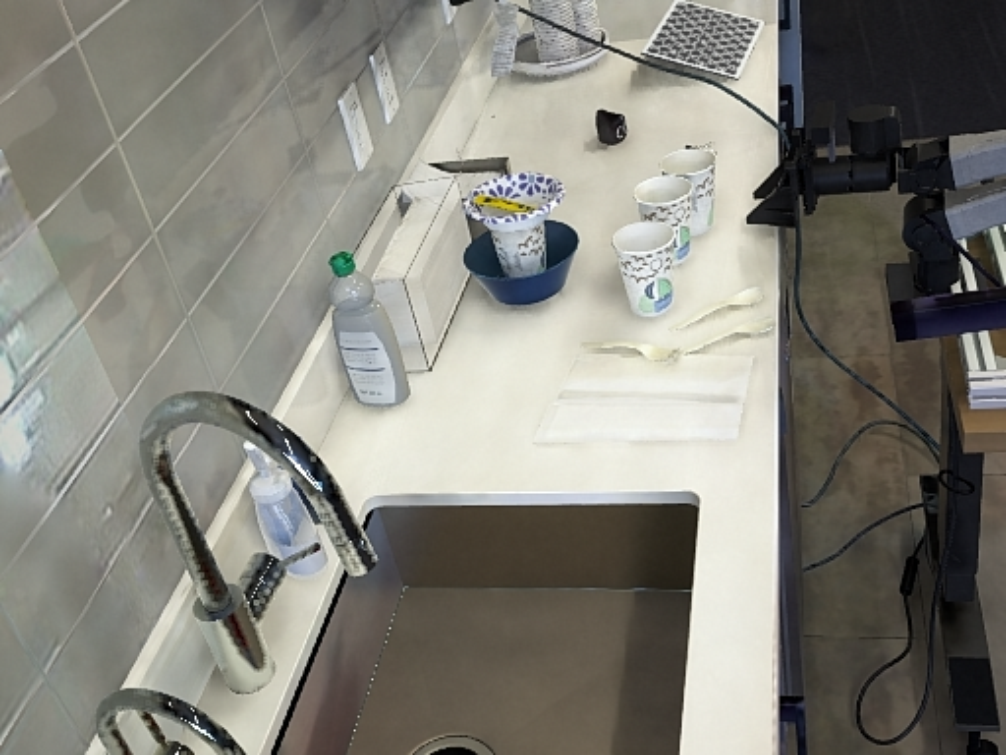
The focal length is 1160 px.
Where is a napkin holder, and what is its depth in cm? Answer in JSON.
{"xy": [447, 168], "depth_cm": 194.7}
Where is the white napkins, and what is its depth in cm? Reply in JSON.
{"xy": [667, 390], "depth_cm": 150.2}
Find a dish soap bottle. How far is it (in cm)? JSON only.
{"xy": [370, 384], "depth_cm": 156.7}
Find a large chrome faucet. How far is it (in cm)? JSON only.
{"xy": [152, 443], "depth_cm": 103.3}
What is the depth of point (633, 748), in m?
1.276
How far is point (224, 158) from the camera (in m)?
1.352
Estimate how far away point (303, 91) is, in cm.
157.3
